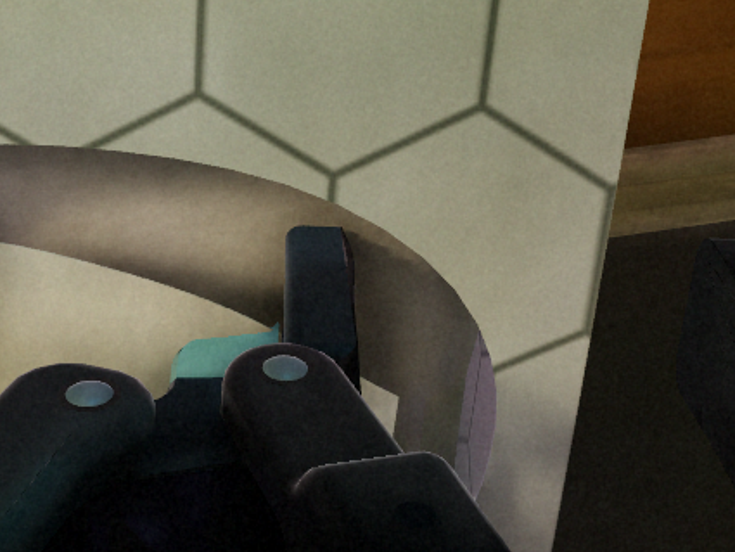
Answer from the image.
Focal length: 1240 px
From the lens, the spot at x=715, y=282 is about 16.0 centimeters away.
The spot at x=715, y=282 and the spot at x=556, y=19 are 5.0 centimeters apart.
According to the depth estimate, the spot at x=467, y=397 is 21.4 centimeters from the camera.
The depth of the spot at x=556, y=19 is 12.4 centimeters.
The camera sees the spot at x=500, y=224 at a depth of 13.3 centimeters.
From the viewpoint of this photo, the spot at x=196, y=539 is 11.7 centimeters away.
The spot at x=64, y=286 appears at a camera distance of 13.5 centimeters.
